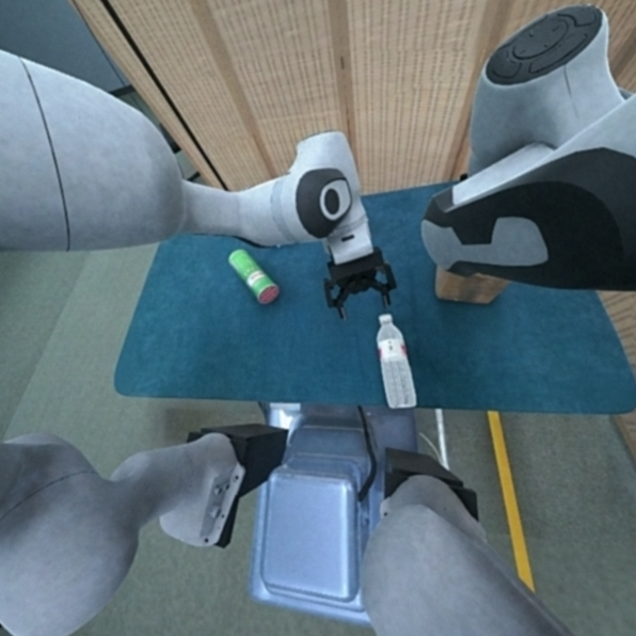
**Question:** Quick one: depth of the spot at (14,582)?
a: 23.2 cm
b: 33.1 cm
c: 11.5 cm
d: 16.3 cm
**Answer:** a

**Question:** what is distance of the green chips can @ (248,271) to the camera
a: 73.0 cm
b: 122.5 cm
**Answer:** a

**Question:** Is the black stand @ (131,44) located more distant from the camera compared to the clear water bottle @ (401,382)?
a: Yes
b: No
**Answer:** a

